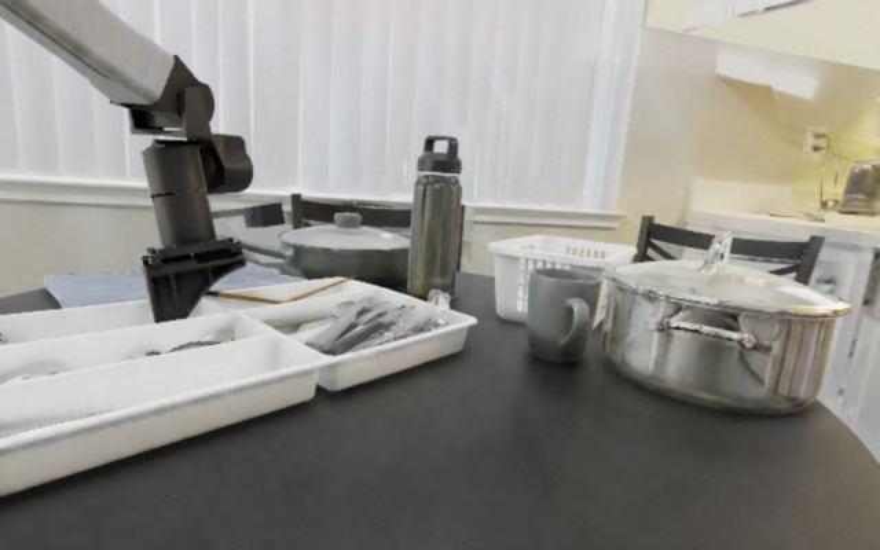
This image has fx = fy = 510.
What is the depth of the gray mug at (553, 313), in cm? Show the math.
Actual size ~ 8.1 cm
Edge pixels: (526, 309), (593, 320)
Apparent size = sqrt((593 - 526)**2 + (320 - 309)**2) = 68 px
Depth = focal length * actual size / apparent size = 510 * 8.1 / 68 = 60.8 cm
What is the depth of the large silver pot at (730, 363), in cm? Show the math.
Actual size ~ 10.6 cm
Edge pixels: (708, 406), (724, 308)
Apparent size = sqrt((724 - 708)**2 + (406 - 308)**2) = 99 px
Depth = focal length * actual size / apparent size = 510 * 10.6 / 99 = 54.6 cm
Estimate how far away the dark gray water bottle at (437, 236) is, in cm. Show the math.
Actual size ~ 8.6 cm
Edge pixels: (409, 234), (459, 238)
Apparent size = sqrt((459 - 409)**2 + (238 - 234)**2) = 50 px
Depth = focal length * actual size / apparent size = 510 * 8.6 / 50 = 87.7 cm
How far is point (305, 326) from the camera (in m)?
0.629
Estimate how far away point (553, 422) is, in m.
0.468
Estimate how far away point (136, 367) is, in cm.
42.8
